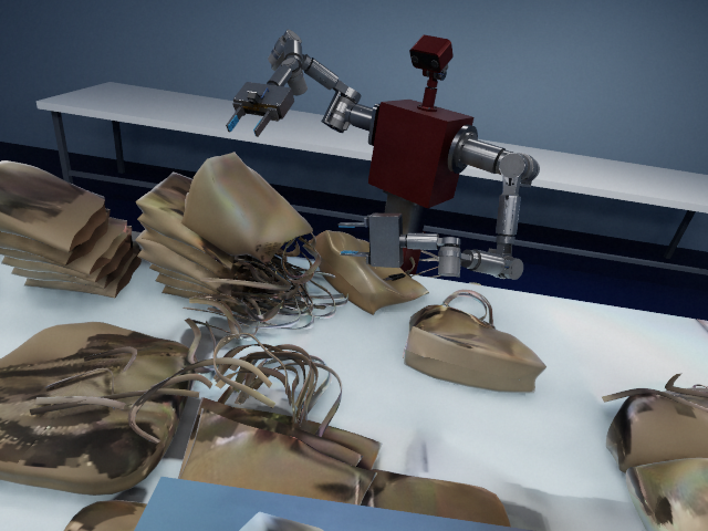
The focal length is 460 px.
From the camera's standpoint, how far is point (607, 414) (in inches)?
47.56

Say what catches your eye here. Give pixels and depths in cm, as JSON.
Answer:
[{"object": "tan tote bag", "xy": [227, 198], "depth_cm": 113.2}]

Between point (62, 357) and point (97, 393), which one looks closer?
point (97, 393)

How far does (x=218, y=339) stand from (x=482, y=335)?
72.3 cm

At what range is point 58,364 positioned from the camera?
1.00 metres

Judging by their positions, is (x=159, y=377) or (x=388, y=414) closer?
(x=159, y=377)

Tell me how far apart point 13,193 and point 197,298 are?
0.51m

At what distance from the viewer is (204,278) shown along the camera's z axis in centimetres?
119.3

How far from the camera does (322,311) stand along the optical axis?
4.698 ft

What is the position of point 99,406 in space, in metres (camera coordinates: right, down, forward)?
(-0.514, 0.284, 0.931)

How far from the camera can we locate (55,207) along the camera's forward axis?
1.17m

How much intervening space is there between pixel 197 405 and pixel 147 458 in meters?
0.20

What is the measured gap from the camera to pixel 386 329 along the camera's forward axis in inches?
55.03

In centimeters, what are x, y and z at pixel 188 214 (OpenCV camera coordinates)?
(-42.1, -13.1, 117.6)

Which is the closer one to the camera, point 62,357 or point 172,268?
point 62,357

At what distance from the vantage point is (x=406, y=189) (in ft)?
5.17

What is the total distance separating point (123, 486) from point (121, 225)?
0.82 metres

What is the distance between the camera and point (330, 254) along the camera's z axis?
1545 millimetres
